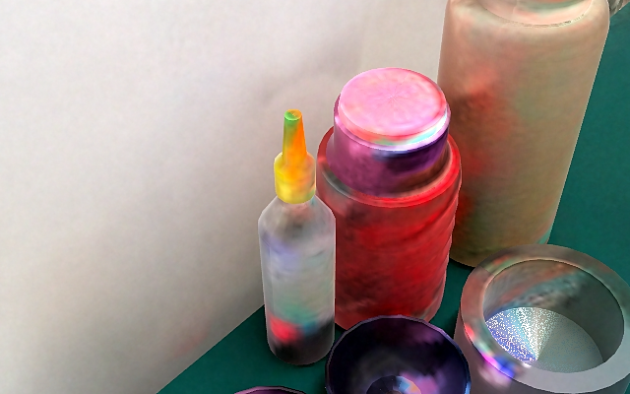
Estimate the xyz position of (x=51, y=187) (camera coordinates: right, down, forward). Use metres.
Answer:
(-0.119, -0.004, 0.386)

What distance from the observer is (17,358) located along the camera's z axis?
42.8cm

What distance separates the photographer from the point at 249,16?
1.404 feet

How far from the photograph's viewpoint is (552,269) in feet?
1.634

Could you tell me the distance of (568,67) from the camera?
42.9cm

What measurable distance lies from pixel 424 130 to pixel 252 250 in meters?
0.177

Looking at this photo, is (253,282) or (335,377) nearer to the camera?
(335,377)

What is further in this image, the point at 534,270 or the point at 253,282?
the point at 253,282

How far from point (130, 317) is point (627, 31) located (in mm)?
488

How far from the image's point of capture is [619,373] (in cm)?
44.0

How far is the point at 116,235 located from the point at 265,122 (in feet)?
0.350

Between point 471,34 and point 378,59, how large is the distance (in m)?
0.115

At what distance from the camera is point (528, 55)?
1.386ft

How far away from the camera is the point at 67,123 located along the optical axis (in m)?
0.374

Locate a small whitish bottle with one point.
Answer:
(297, 238)

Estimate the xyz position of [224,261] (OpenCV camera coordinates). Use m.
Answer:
(-0.055, 0.040, 0.527)

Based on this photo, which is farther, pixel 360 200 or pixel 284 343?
pixel 284 343

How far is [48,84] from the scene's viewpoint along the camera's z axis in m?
0.355
